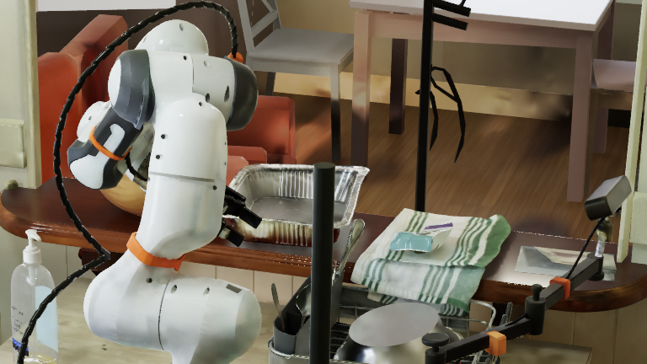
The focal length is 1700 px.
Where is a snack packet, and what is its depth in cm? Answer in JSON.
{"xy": [430, 232], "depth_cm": 316.0}
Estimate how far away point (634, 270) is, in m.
3.17
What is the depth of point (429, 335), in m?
2.29
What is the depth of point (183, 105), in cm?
235.6
